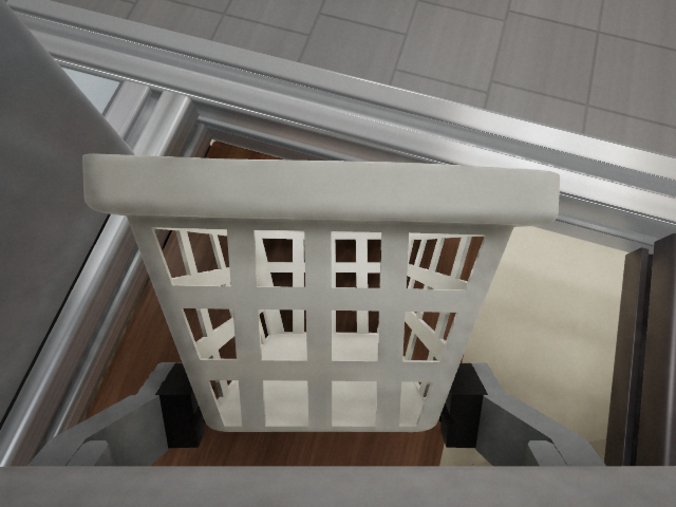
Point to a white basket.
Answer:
[282,374]

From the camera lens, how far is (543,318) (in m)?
0.348

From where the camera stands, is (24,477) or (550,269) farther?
(550,269)

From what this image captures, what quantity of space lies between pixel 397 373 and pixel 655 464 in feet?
0.476

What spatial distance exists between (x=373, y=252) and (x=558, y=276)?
218 millimetres

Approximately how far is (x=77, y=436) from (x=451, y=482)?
0.081m

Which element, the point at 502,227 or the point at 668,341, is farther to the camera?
the point at 668,341

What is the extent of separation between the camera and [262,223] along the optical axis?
89 millimetres

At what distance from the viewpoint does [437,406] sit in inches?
4.04

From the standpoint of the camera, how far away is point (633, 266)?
8.62 inches

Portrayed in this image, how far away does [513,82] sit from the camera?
1313mm

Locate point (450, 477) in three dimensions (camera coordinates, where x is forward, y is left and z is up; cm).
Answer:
(7.3, -2.0, -4.0)

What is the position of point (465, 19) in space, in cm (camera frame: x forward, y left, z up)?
(139.0, -43.0, 79.0)

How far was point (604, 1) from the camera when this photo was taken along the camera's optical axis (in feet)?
4.650

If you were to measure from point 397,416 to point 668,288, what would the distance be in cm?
16.4

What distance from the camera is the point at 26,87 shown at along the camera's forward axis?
134 mm

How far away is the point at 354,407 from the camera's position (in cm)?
11.7

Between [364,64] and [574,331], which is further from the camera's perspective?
[364,64]
